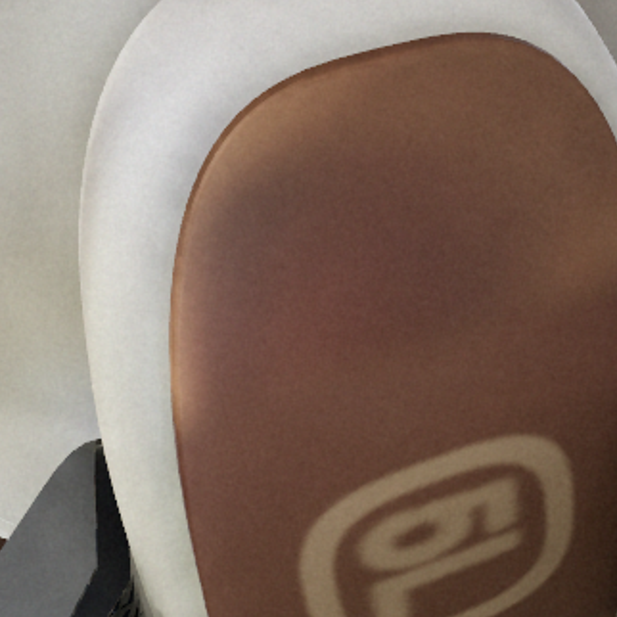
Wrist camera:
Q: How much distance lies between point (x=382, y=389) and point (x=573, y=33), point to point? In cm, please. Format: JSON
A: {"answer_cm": 2.8}
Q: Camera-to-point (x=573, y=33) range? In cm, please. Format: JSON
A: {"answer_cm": 8.4}
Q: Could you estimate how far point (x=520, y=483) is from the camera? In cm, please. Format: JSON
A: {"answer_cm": 10.2}
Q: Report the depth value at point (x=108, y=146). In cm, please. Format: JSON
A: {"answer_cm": 8.4}
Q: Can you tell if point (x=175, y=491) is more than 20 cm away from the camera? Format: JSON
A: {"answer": false}
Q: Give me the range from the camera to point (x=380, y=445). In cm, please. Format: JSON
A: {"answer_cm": 9.5}
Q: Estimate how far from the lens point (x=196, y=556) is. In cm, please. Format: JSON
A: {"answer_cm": 9.8}
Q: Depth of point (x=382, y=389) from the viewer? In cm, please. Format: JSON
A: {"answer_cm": 9.2}
